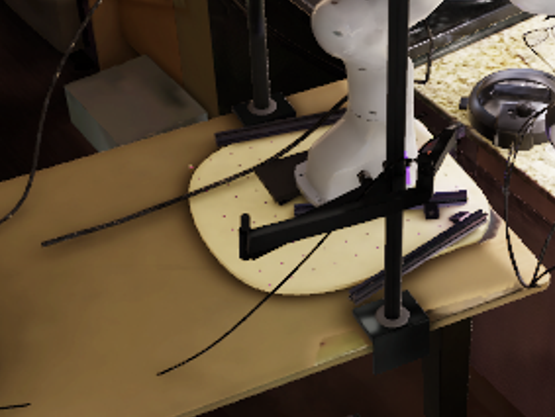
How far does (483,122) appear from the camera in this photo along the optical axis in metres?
2.978

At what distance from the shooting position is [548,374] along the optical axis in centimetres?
319.8

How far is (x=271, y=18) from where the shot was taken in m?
3.479

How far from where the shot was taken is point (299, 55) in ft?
10.829

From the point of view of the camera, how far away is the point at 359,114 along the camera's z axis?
2.379 metres

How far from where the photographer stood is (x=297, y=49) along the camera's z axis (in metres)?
3.304

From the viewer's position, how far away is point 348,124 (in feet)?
7.916

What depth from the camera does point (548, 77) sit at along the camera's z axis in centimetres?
305.9

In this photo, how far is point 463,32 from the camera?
3.236 meters
